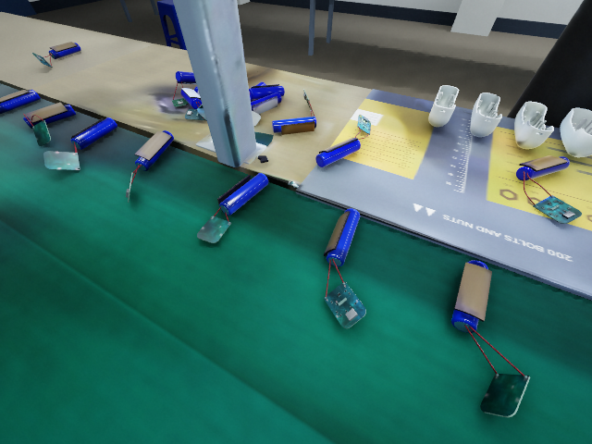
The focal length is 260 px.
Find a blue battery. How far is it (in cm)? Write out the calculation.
Pixel: (302, 126)
Edge pixels: (273, 128), (316, 122)
Size in pixels = √((316 − 273)² + (128 − 122)²) = 43 px
Actual size ≈ 6.6 cm
Depth = focal length × actual size ÷ size in pixels = 260 × 6.6 ÷ 43 = 39.9 cm
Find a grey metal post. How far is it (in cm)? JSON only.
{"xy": [233, 135], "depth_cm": 31.1}
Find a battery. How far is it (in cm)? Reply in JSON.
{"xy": [6, 102], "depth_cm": 44.9}
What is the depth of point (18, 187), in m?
0.331
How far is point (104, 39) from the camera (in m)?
0.704
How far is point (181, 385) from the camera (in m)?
0.191
